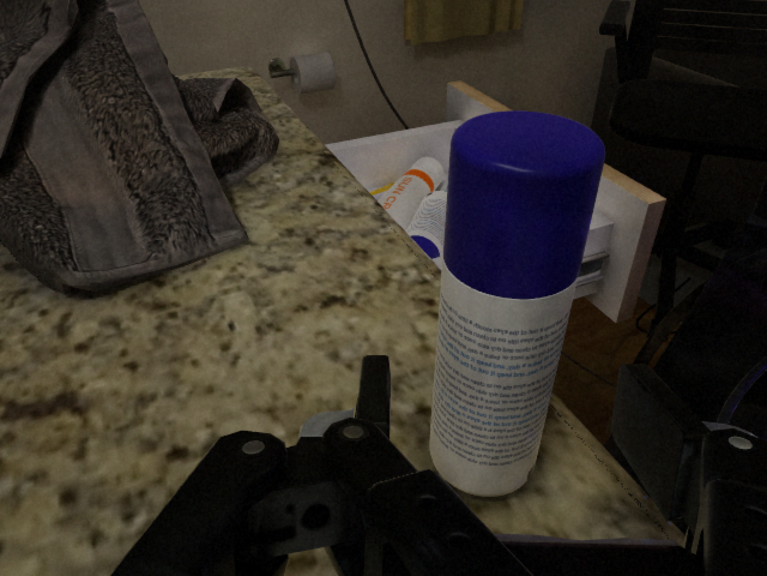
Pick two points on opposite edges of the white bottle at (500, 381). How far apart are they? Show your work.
Real size ≈ 3.4 cm
Opposite edges: (435, 370), (551, 391)
Apparent size = √((551 - 435)² + (391 - 370)²) = 118 px
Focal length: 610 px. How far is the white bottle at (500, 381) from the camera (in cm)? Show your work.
Depth = focal length · real size / apparent size = 610 · 3.4 / 118 = 17.6 cm
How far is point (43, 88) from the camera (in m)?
0.345
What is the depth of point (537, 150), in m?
0.140
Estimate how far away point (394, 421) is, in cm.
23.2
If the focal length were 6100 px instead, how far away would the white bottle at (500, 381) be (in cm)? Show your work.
Depth = focal length · real size / apparent size = 6100 · 3.4 / 118 = 175.8 cm
